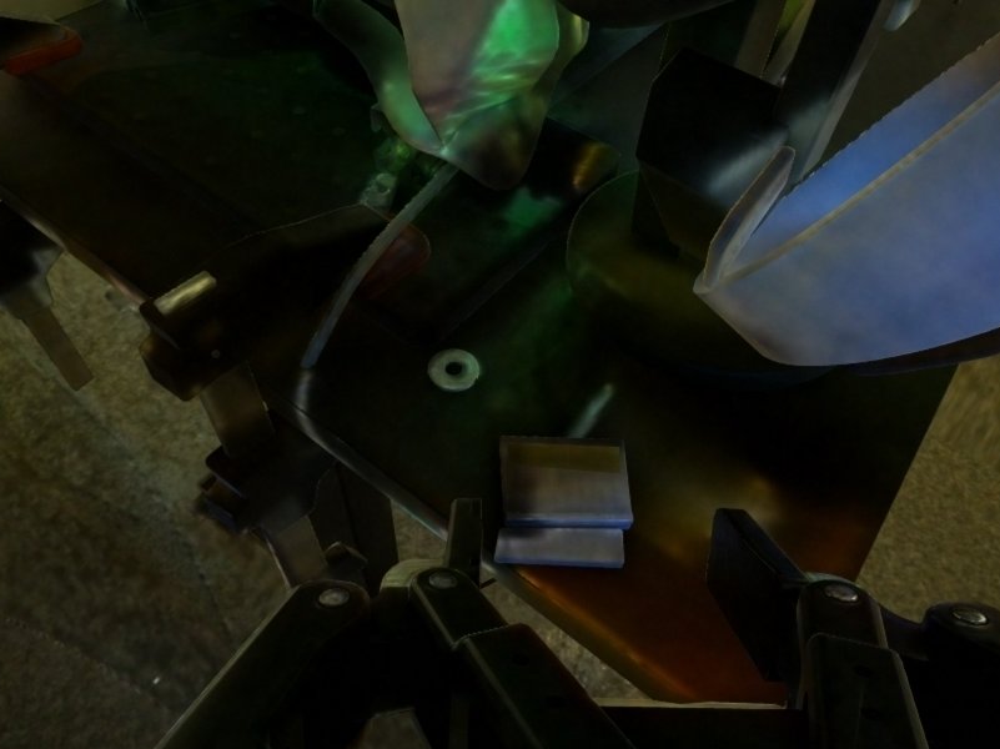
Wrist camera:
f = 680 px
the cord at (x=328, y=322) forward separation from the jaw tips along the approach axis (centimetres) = 8.6
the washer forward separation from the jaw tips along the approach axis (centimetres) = 8.3
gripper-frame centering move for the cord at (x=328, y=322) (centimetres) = left by 8.1, up by 4.0
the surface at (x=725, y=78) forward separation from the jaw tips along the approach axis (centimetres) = 2.5
